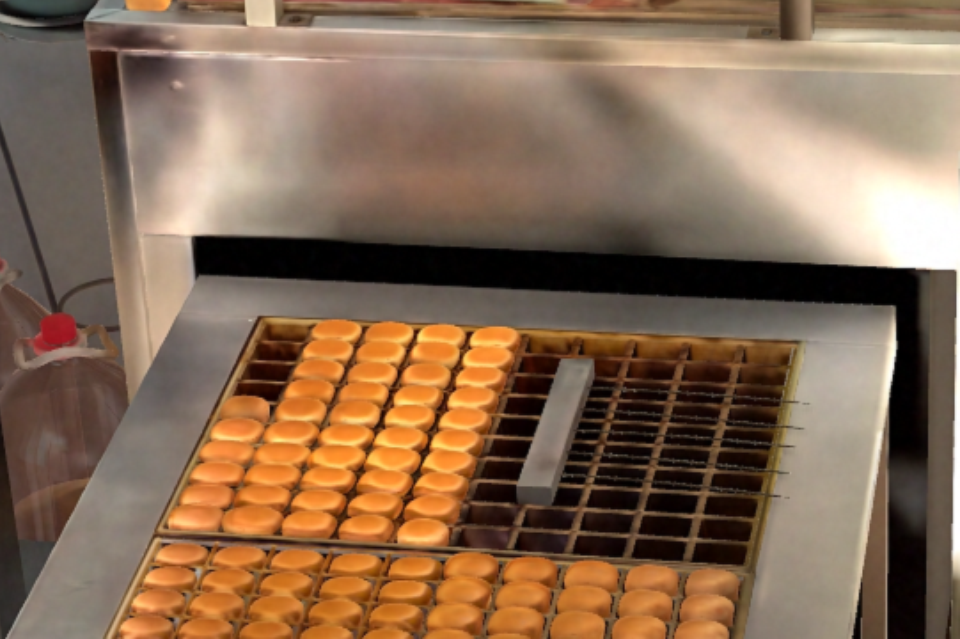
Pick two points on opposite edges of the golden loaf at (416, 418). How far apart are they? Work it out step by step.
Physical size ~ 5.8 cm
Endpoints: (385, 418), (434, 418)
Size in the image = 434 - 385 = 49 px
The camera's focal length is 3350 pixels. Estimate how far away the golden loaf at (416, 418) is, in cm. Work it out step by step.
Depth = focal length * physical size / size in the image = 3350 * 5.8 / 49 = 396.5 cm
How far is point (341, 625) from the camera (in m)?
3.57
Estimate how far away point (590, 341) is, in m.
4.09
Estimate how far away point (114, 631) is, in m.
3.60
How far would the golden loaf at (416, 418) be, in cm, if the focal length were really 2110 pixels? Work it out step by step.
Depth = focal length * physical size / size in the image = 2110 * 5.8 / 49 = 249.8 cm
